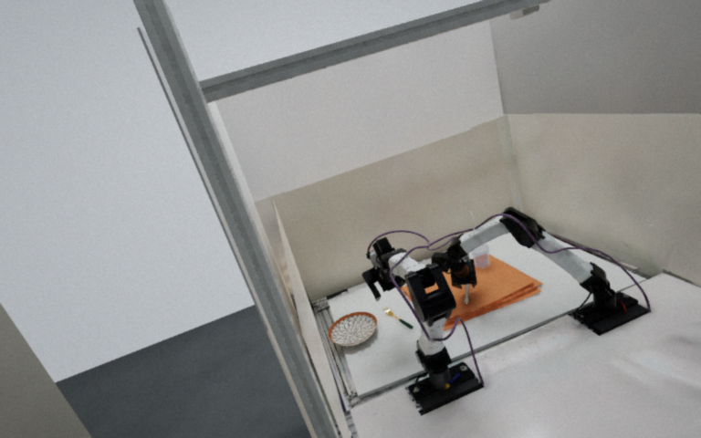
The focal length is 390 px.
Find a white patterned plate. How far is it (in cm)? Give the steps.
Location: (340, 330)
Edges: (328, 337), (376, 321)
Size in pixels = √((376 - 328)² + (337 - 321)²) = 51 px
Physical size ≈ 20.3 cm
Depth = focal length × physical size / size in pixels = 390 × 20.3 / 51 = 155.2 cm
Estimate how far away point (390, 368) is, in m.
1.334
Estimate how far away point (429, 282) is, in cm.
100.7
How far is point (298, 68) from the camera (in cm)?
57.8
